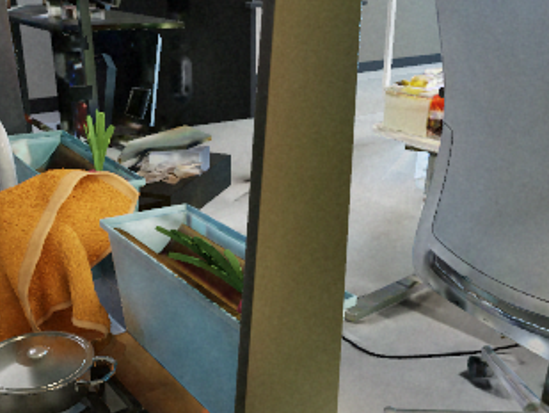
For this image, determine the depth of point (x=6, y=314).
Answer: 67.4 cm
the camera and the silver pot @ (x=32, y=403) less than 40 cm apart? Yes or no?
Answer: No
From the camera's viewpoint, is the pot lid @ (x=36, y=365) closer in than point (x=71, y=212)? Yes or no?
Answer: Yes
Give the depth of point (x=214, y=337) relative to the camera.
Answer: 49.5 cm
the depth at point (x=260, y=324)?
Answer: 39.3 cm
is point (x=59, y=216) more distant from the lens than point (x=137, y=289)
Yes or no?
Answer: Yes
